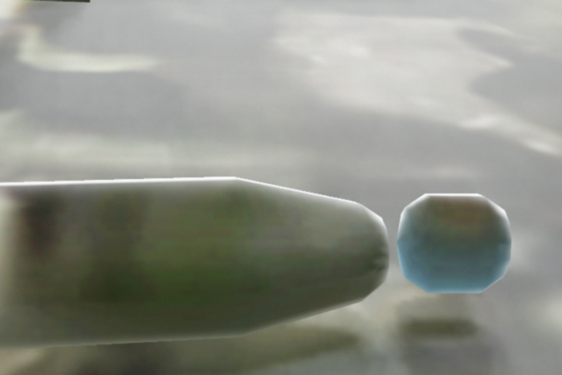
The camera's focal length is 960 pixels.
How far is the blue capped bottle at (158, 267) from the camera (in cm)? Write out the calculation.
Physical span: about 4.0 cm
Edge pixels: (156, 178), (160, 341)
Span in pixels = sqrt((160 - 156)^2 + (341 - 178)^2) = 163 px
Depth = focal length * physical span / span in pixels = 960 * 4.0 / 163 = 23.6 cm
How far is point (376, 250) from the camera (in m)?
0.241
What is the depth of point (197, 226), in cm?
22.8
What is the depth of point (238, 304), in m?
0.231
